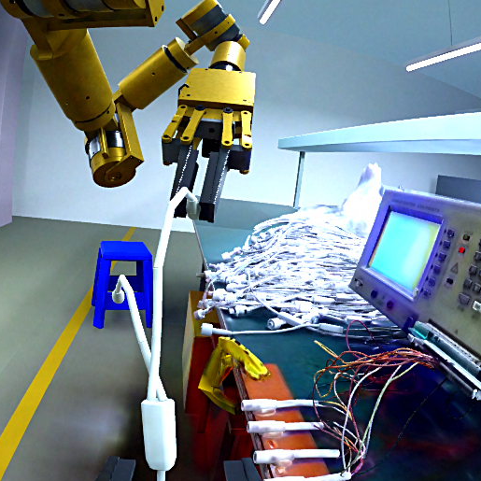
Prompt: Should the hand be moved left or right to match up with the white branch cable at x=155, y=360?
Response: Left, I think.

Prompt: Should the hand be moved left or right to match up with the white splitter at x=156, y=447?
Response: Left, I think.

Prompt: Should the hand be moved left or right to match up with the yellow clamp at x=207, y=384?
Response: Right, I think.

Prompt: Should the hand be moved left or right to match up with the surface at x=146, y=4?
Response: Left, I think.

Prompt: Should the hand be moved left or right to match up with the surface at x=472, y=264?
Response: Right, I think.

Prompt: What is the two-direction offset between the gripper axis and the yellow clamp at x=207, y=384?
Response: Shift 3.0 cm to the right and 6.7 cm down.

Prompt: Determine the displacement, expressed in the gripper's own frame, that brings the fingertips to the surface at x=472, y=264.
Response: Using the gripper's own axes, the move from the fingertips to the surface at x=472, y=264 is 30.3 cm to the right, 9.0 cm up and 14.8 cm forward.

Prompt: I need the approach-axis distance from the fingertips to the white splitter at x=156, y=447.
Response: About 2.8 cm.

